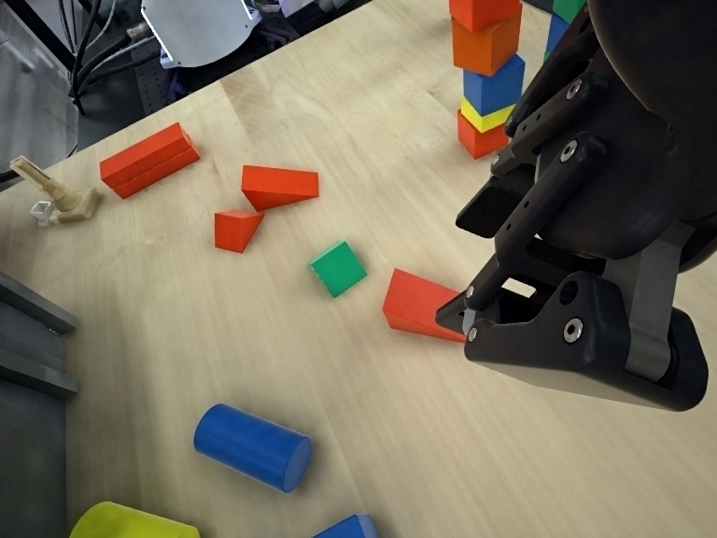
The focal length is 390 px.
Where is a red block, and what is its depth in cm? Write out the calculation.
Location: (127, 162)
Edges: (100, 178), (186, 133)
Span in the image = √((186 - 100)² + (178 - 133)²) = 97 px
Actual span ≈ 9.1 cm
Distance = focal length × actual span / span in the image = 390 × 9.1 / 97 = 36.6 cm
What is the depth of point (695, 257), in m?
0.08
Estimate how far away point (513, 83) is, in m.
0.25
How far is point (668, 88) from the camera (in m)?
0.07
